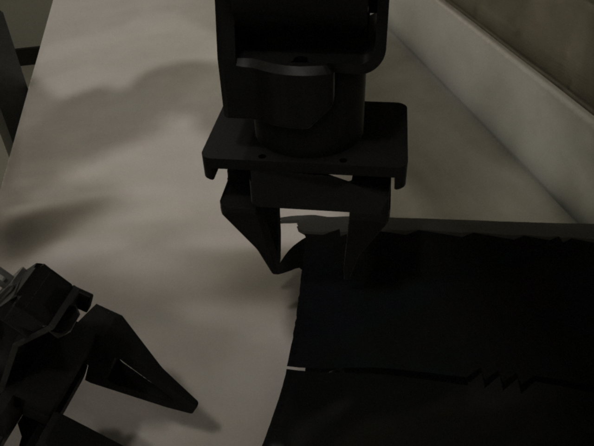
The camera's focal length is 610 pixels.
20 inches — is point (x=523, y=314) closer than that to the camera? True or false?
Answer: True.
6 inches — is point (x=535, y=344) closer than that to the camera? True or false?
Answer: False.
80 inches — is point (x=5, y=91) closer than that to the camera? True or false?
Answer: True.
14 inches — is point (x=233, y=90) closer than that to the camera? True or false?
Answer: True.
